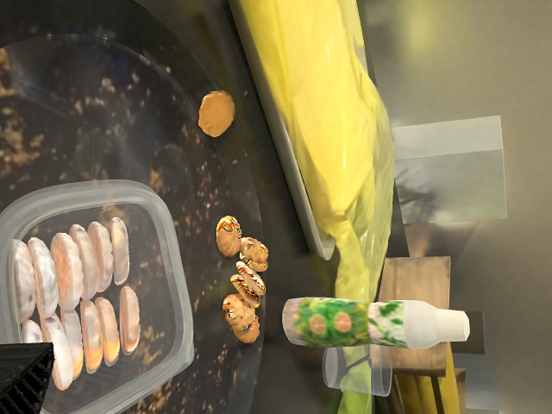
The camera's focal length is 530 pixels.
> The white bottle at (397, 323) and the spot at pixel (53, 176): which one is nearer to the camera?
spot at pixel (53, 176)
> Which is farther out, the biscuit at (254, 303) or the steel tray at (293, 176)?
steel tray
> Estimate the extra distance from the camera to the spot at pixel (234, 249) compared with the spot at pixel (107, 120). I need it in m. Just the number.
0.139
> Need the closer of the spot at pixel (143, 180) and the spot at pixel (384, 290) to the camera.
spot at pixel (143, 180)
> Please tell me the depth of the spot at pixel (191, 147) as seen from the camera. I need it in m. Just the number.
0.458
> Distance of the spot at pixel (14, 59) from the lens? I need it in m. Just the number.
0.292
